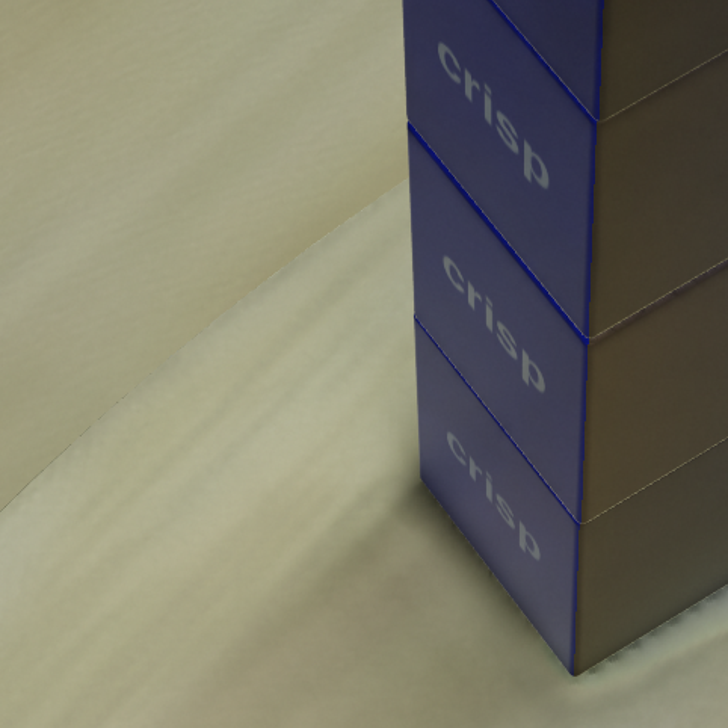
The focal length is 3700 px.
How far does the surface at [550, 701] lie from the point of view of this shot? Measure in centimetres.
Answer: 61.5
Camera-wise, the surface at [470, 106] or the surface at [24, 559], which is closer?
Answer: surface at [470, 106]
depth of the surface at [674, 118]
Measure in centimetres.
Answer: 48.6
Hey, which is nearer the camera, the surface at [177, 243] or the surface at [446, 243]?
Answer: surface at [446, 243]
is the surface at [459, 715] further away than 30 cm from cam
Reply YES or NO.
Answer: YES
How far from the surface at [550, 701] is the surface at [177, 243]? Measure in centimetres.
Answer: 25.3
